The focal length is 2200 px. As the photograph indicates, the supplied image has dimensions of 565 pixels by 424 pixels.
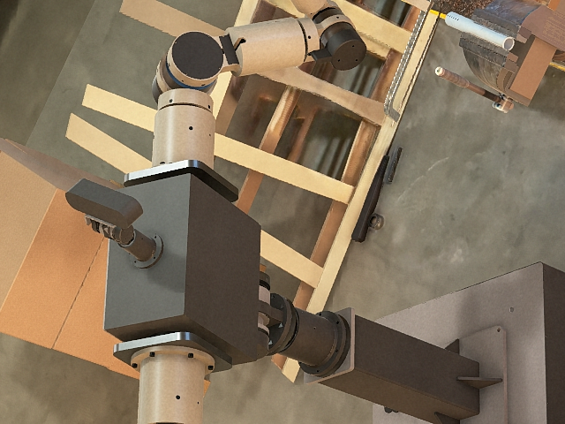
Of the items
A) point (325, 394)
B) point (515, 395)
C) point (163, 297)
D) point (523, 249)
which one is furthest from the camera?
point (325, 394)

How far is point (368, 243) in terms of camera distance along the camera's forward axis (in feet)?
18.303

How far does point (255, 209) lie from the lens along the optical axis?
19.533 feet

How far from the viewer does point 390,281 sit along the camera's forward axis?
5.474 meters

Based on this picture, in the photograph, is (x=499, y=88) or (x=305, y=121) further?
(x=305, y=121)

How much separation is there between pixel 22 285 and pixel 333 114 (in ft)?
3.201

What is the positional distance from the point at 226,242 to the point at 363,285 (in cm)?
140.3

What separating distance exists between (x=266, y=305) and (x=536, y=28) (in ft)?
2.547

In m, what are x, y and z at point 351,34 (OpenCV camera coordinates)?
(0.136, -0.350, 4.340)

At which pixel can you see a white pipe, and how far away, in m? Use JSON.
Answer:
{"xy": [455, 19], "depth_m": 4.121}

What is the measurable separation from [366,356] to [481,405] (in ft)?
1.127

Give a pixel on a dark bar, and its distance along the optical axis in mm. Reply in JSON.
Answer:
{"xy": [368, 203], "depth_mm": 5592}

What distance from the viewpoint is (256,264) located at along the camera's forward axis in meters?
4.268

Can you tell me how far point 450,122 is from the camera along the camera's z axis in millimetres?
5500

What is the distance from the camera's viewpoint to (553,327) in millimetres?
4661

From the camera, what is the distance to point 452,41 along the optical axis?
5.591 m

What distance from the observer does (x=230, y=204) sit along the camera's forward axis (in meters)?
4.222

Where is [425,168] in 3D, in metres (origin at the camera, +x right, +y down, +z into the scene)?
(0.359, -0.109, 5.512)

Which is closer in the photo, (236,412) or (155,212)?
(155,212)
